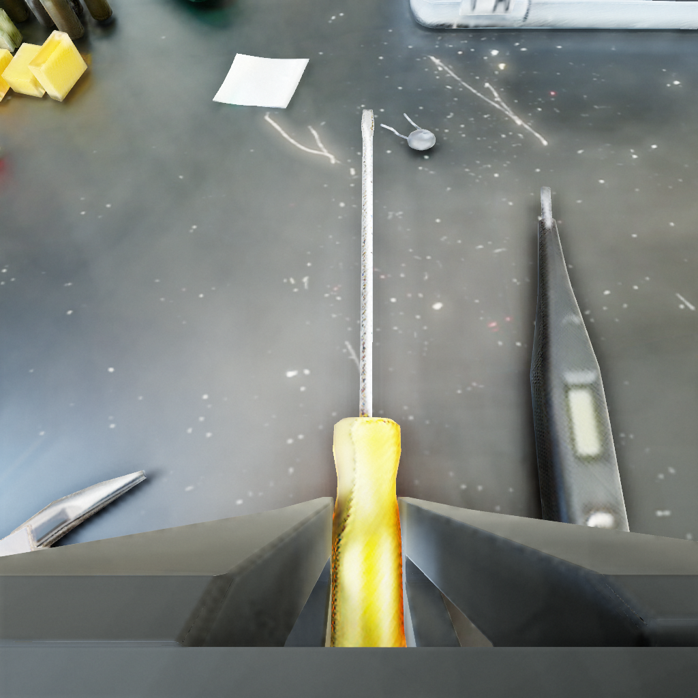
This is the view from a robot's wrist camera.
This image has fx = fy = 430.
So how far is the yellow capacitor at x=66, y=65 from the thermistor at x=424, y=141? (in cm) Roughly is fine. Return JSON.
=> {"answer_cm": 14}
So how far is the yellow handled screwdriver at x=369, y=585 from the white sticker at x=264, y=76? (in cm) Roughly is fine. Return JSON.
=> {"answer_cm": 17}
If I'm looking through this camera, how far away is the yellow capacitor at x=66, y=65? (in cm) Roughly is fine. Return JSON.
=> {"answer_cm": 16}
Give the depth of the thermistor relative to the camera. (in cm) Roughly is fine. Return JSON.
=> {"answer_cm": 15}
